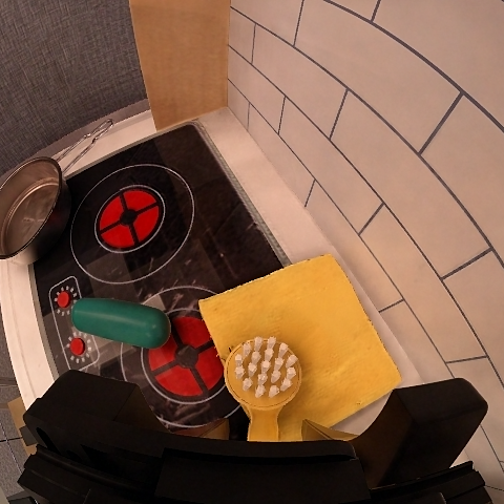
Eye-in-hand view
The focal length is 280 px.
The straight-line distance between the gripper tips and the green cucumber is 9.4 centimeters.
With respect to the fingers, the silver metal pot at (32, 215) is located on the left.
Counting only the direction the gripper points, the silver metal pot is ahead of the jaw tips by 8.2 centimeters.
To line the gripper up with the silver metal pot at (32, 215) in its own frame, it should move 21.3 centimeters left and 11.6 centimeters up.
